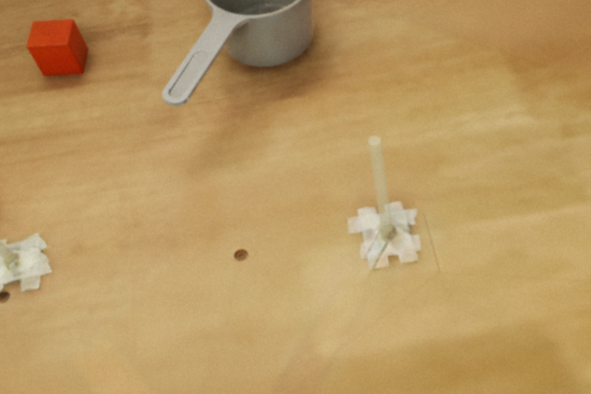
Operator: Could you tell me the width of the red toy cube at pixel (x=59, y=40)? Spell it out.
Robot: forty-six millimetres
